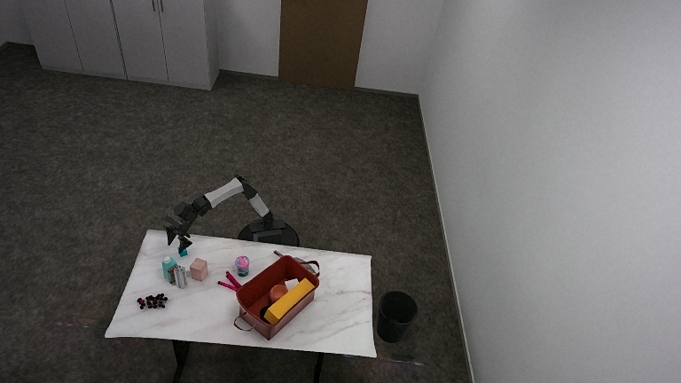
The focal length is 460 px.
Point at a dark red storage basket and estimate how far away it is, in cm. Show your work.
Position in the image: (247, 293)
Opposite edges: (258, 274), (296, 315)
Span in the image = √((296 - 258)² + (315 - 274)²) = 56 px
Actual span ≈ 27.2 cm
Distance = focal length · actual span / span in the image = 460 · 27.2 / 56 = 223.4 cm
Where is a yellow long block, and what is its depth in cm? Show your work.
Position in the image: (299, 293)
Opposite edges: (267, 319), (309, 281)
Span in the image = √((309 - 267)² + (319 - 281)²) = 57 px
Actual span ≈ 28.1 cm
Distance = focal length · actual span / span in the image = 460 · 28.1 / 57 = 226.8 cm
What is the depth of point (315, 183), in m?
4.12
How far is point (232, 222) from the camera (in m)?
3.65
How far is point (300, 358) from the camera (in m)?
2.86
